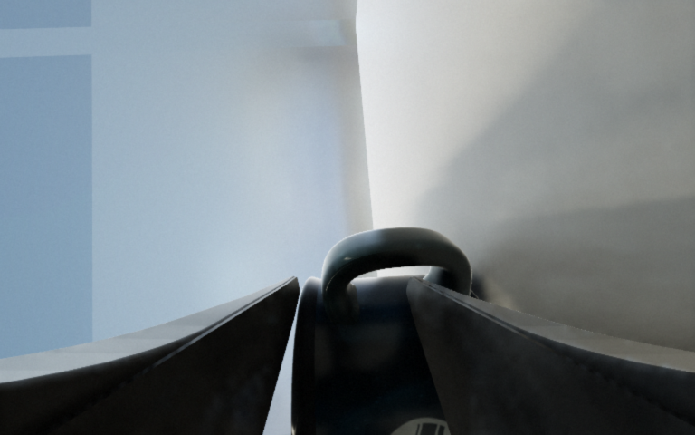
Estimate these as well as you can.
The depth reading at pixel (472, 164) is 108 mm.
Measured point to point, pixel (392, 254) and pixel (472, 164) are 66 mm apart.
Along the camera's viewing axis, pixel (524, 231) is 81 mm out.
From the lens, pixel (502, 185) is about 90 mm away.
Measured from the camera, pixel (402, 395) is 83 mm away.
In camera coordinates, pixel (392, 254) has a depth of 89 mm.
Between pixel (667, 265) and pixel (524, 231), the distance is 35 mm.
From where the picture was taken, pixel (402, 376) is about 85 mm away.
